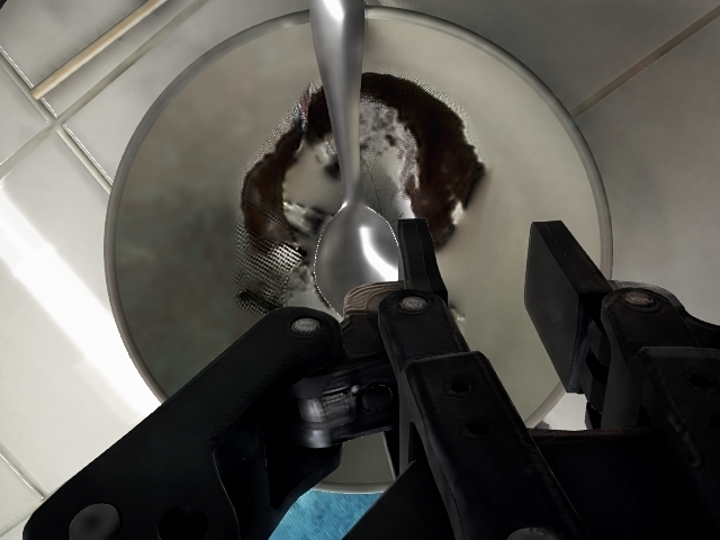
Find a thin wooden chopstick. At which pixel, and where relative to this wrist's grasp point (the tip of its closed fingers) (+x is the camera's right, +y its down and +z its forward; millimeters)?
(57,74), offset (-134, -67, 89)

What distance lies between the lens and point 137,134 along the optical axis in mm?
204

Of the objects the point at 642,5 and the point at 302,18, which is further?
the point at 642,5

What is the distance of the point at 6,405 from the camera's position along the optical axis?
0.977 feet

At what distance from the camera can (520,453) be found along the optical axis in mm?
85

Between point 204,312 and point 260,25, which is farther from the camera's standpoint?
point 204,312

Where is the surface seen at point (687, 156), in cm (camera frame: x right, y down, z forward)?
(11.8, -4.1, 27.2)

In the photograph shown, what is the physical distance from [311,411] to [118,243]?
0.116m

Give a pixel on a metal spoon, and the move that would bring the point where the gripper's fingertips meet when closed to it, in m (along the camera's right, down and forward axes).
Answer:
(361, 243), offset (-0.026, -0.007, 0.094)

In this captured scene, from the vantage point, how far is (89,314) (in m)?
0.288

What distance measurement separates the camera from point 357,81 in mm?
212

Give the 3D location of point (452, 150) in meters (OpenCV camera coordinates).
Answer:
(0.032, -0.042, 0.261)

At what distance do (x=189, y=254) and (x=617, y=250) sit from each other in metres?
0.157

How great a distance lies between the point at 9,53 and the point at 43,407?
0.453 feet

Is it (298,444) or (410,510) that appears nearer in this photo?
(410,510)

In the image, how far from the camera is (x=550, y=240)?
6.15 inches

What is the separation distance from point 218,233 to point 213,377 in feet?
0.542

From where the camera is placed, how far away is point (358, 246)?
26.6cm

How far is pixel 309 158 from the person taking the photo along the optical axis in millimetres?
263
